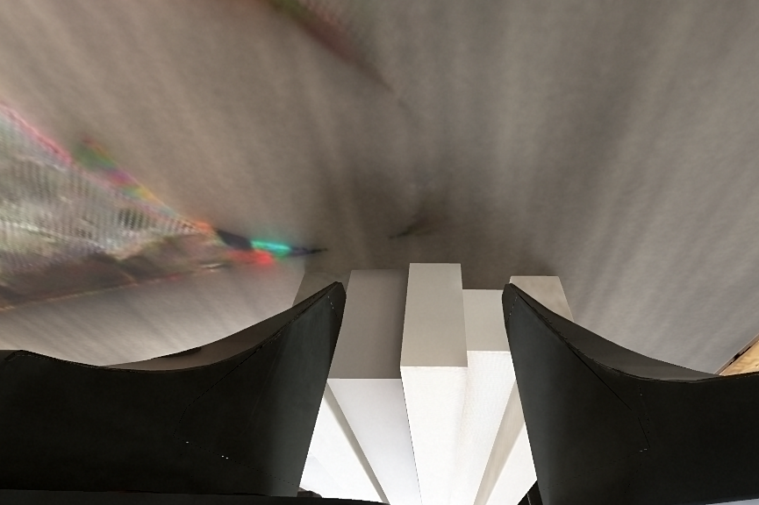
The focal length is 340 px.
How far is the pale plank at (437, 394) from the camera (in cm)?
14.4
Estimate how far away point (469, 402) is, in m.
0.172
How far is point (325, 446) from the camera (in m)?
0.172
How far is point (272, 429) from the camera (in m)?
0.089
